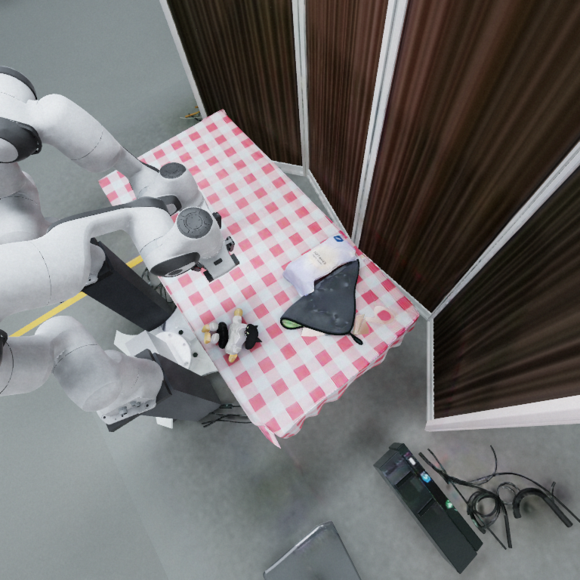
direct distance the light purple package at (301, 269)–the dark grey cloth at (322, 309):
0.5 feet
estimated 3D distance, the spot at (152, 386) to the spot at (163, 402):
0.5 feet
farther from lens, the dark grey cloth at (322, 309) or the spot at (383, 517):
the spot at (383, 517)
